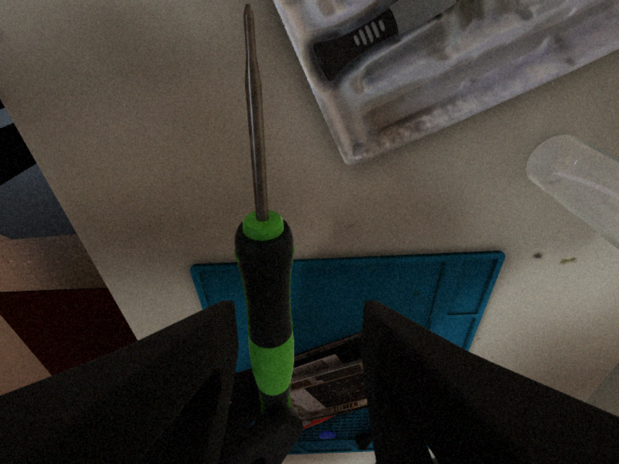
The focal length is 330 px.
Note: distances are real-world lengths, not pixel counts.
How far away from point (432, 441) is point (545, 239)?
9.97 inches

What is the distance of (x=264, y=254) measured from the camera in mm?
69

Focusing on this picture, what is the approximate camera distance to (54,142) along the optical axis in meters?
0.187

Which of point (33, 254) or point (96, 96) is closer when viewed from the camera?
point (96, 96)

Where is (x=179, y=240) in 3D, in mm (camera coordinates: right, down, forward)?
(-91, 6, 229)

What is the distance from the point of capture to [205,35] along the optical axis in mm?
159

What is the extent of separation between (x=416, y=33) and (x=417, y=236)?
12.8 centimetres

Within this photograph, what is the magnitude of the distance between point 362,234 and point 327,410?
0.702ft

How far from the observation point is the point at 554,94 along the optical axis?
178 mm

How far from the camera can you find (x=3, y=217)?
77.9 centimetres

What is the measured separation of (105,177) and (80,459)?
0.690 ft

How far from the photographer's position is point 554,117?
185mm

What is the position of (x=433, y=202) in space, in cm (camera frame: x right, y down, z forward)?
(8.1, -1.9, 21.6)

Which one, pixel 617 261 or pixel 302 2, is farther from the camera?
pixel 617 261

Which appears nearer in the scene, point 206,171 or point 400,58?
point 400,58

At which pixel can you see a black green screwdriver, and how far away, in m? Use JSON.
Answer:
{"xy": [267, 242], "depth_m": 0.068}

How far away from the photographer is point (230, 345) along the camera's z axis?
7.0 cm

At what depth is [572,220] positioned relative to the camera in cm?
22.6
